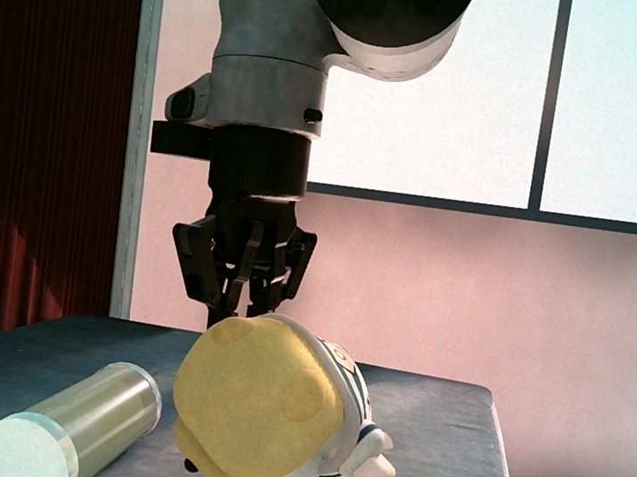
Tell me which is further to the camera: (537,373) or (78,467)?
(537,373)

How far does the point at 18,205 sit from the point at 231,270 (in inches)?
42.74

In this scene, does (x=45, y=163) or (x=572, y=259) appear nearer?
(x=45, y=163)

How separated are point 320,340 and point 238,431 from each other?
0.09 meters

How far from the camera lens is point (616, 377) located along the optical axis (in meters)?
2.07

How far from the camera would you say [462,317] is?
2169 millimetres

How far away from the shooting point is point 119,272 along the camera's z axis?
5.299ft

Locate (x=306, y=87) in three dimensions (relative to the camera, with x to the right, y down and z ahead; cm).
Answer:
(-0.9, -10.7, 43.3)

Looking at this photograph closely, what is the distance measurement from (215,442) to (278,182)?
18.0cm

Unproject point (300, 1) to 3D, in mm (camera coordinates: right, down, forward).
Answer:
(-12, -164, 422)

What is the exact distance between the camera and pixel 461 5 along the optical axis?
1.124 ft

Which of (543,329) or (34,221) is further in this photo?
(543,329)

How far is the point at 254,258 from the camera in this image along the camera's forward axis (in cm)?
46.2

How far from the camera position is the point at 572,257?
208.3cm

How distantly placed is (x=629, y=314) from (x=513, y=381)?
1.463 ft

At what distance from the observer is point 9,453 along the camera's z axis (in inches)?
16.83

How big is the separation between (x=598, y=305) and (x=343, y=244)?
35.44 inches

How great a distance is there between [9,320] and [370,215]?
4.103ft

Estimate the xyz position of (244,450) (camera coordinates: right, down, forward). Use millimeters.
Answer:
(-43, 124, 356)

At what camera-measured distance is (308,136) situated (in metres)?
0.46

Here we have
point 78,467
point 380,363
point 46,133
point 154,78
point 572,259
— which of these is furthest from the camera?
point 380,363

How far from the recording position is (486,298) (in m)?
2.15

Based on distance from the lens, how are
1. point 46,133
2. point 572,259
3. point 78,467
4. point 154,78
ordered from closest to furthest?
point 78,467
point 46,133
point 154,78
point 572,259
